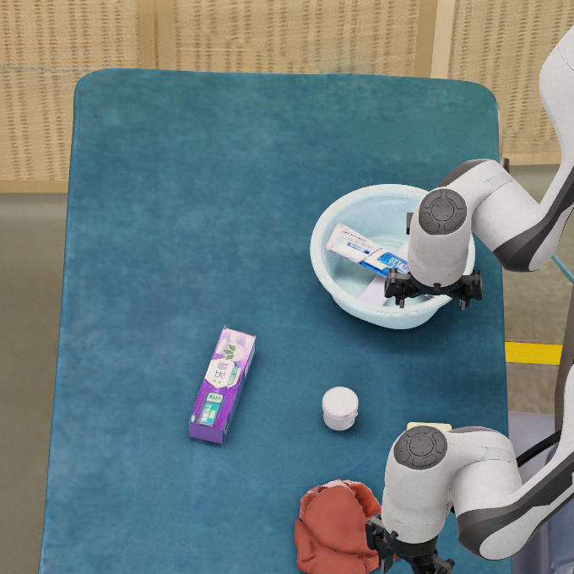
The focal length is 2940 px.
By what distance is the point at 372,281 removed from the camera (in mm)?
4679

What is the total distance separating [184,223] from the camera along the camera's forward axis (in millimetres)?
4758

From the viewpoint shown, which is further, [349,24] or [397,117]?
[349,24]

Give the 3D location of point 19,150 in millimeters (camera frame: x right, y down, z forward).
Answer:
(-512, -261, 5633)

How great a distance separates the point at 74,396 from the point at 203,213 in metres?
0.41

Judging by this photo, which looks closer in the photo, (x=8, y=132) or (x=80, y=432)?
(x=80, y=432)

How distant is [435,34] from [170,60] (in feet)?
1.63

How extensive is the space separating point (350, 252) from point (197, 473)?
44.7 cm

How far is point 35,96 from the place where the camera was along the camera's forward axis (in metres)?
5.50

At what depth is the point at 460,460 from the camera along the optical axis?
12.784ft

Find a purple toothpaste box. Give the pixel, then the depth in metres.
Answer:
(239, 361), 4.548 metres

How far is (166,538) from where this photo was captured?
4400 millimetres

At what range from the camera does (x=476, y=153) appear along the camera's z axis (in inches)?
191.31

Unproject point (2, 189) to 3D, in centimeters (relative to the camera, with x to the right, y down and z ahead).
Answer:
(-55.5, -19.0, 572.5)

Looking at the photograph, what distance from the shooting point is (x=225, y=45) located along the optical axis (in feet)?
17.78

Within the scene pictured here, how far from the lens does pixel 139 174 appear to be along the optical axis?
481.7 centimetres

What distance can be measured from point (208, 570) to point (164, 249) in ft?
1.99

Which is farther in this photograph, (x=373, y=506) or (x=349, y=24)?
(x=349, y=24)
